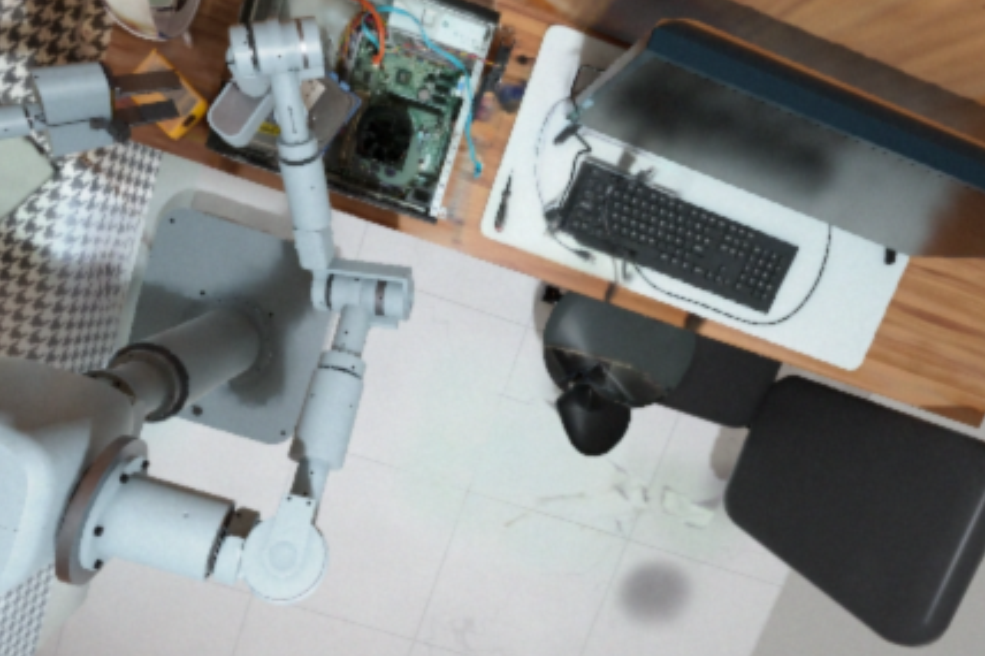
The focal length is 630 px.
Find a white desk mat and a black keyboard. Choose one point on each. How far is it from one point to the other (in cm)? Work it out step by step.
White desk mat: at (850, 307), depth ≈ 126.7 cm
Black keyboard: at (721, 263), depth ≈ 123.1 cm
Gap in the image plane ≈ 28.7 cm
Depth gap = 126.7 - 123.1 = 3.6 cm
Distance = √(gap in the image plane² + depth gap²) = √(28.7² + 3.6²) = 28.9 cm
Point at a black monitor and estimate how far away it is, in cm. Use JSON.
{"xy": [721, 107], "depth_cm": 82.2}
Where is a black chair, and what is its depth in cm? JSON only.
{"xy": [896, 525], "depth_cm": 119.1}
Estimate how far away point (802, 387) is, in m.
1.509
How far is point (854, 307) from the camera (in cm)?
126.7
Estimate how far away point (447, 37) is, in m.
1.075
